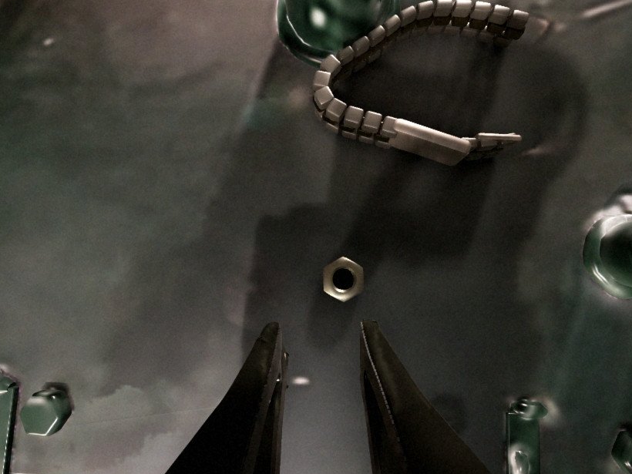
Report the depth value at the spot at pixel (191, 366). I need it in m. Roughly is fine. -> That's 0.13 metres.
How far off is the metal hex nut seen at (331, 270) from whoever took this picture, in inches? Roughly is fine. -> The depth is 5 inches.
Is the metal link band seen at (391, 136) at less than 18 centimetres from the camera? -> yes
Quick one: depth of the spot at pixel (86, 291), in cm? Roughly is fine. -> The camera is 13 centimetres from the spot at pixel (86, 291).
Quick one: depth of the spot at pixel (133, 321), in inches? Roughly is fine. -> It's about 5 inches away.
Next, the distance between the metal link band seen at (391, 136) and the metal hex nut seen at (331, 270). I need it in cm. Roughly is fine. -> I'd say 5 centimetres.
